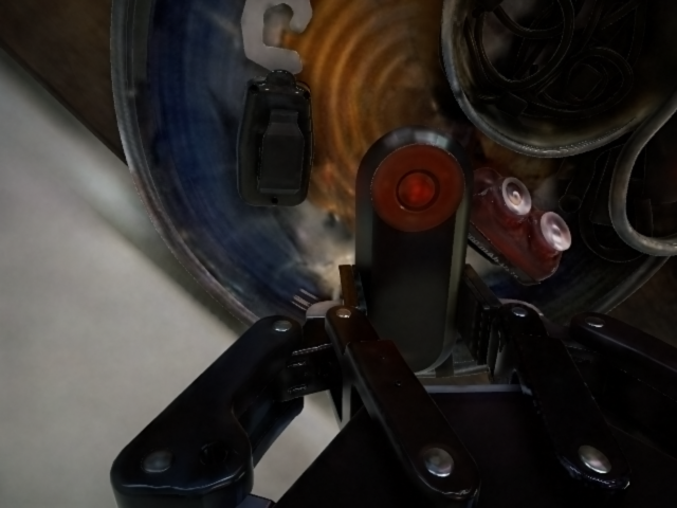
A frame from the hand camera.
For this photo, is point <272, 11> or point <102, 138> closer to the camera? -> point <272, 11>
Tell me if the white hook @ <253, 32> is beyond 40 centimeters from the camera. -> no
I need to know if point <622, 327> is closer than 23 centimeters to the camera. -> yes
Estimate how far from the lens point <474, 436> is. In centimeters, please. Number only. -> 8.2
